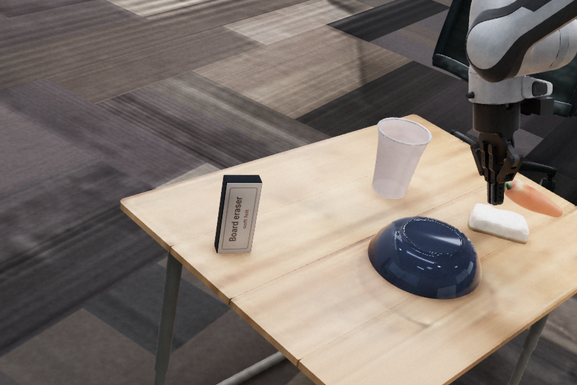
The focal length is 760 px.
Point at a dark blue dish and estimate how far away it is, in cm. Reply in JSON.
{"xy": [445, 273], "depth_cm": 121.6}
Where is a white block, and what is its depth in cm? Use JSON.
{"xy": [498, 222], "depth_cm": 140.8}
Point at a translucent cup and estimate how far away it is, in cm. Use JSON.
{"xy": [397, 161], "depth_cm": 139.7}
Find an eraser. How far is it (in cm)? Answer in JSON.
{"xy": [236, 227], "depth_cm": 118.5}
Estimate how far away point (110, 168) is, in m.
2.296
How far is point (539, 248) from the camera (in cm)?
141.1
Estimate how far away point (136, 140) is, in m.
2.462
